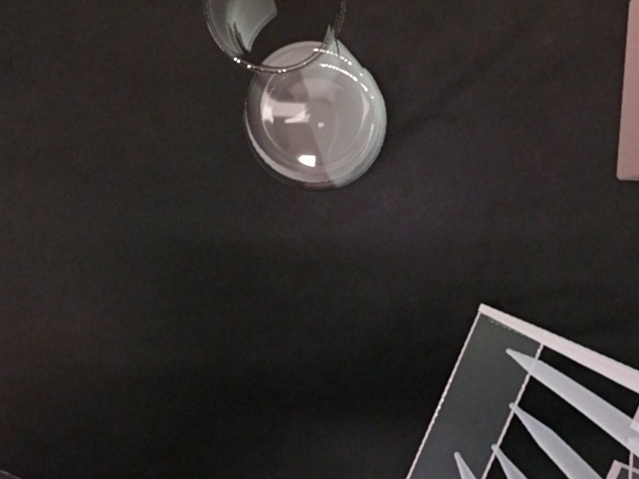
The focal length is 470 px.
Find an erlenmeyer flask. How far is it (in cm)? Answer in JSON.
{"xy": [295, 82], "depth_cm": 17.1}
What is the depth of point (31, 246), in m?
0.29
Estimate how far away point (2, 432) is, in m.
0.30
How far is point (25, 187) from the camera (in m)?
0.29
